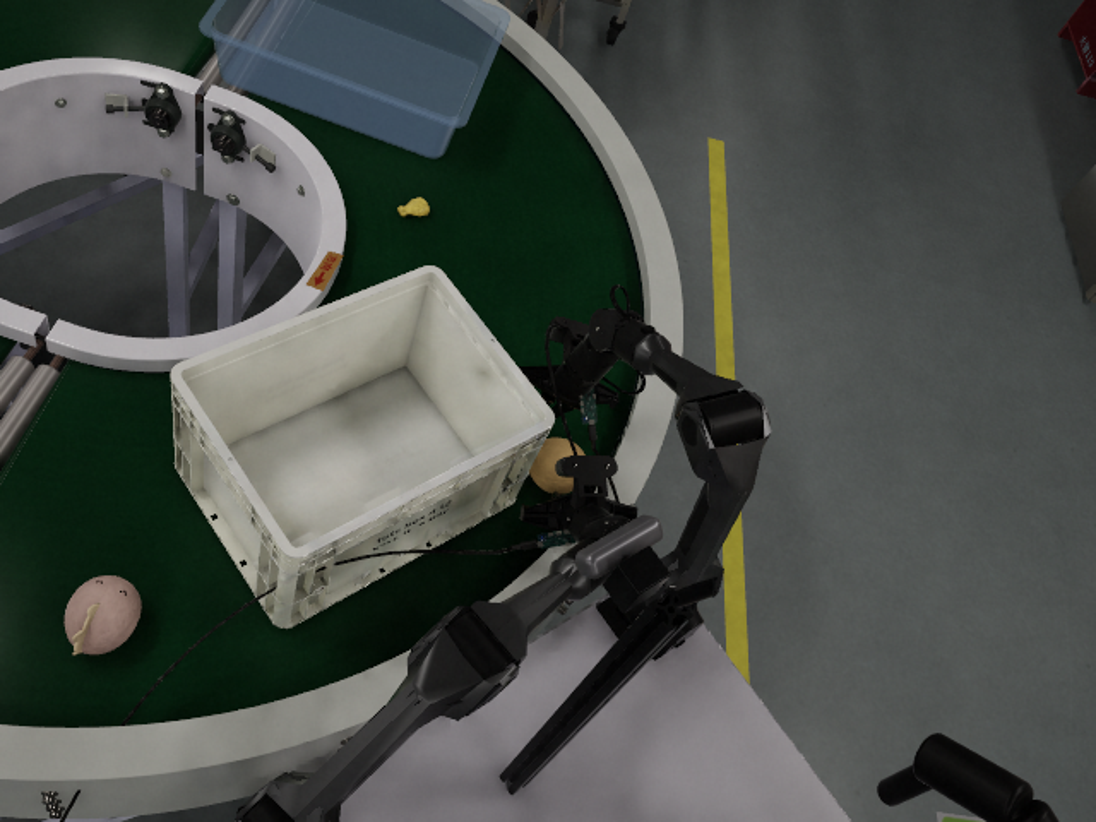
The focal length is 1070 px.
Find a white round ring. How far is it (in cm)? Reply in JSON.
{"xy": [28, 134], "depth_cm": 181.9}
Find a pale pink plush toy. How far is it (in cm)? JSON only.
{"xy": [86, 620], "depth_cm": 126.5}
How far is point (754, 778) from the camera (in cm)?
149.2
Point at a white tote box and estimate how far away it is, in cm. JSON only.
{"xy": [451, 415], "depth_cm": 161.3}
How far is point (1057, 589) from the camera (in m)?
2.825
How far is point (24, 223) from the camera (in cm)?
231.7
